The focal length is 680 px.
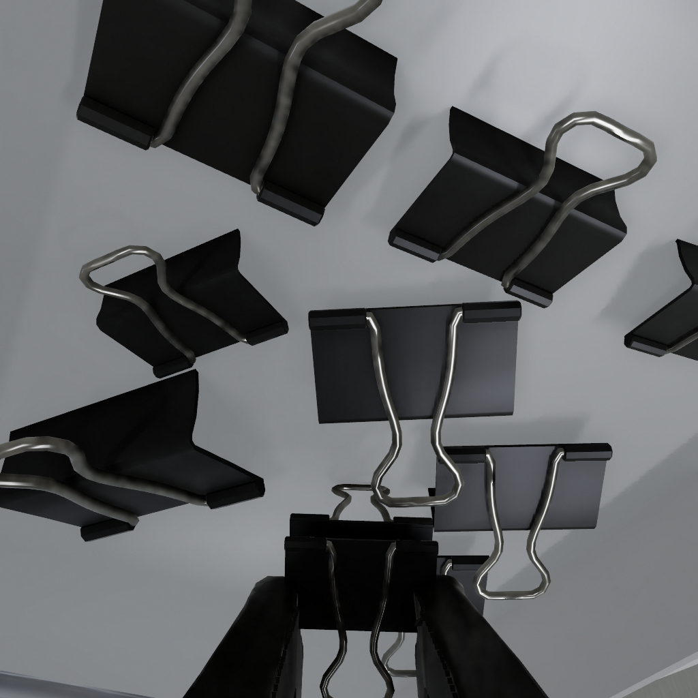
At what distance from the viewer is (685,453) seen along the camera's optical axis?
108 millimetres

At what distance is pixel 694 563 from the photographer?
0.108m

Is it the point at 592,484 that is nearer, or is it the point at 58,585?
the point at 592,484

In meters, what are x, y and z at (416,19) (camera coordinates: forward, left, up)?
(0.063, -0.006, 0.031)

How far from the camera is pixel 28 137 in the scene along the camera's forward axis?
0.070m

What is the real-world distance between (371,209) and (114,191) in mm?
28

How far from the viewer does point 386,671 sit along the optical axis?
0.085 m

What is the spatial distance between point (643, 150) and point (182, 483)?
73 mm

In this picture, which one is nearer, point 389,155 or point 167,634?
point 389,155

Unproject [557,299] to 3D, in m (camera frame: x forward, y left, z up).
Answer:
(0.086, -0.027, 0.006)

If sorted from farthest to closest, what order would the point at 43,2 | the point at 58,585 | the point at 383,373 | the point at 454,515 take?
the point at 58,585
the point at 454,515
the point at 383,373
the point at 43,2

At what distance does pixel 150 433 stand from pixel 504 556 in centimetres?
7.3

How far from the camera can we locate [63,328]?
0.088 meters

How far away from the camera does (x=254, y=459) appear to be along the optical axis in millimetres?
107

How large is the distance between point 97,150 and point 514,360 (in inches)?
2.09

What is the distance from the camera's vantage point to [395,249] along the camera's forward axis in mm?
81

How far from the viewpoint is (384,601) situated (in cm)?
8.4
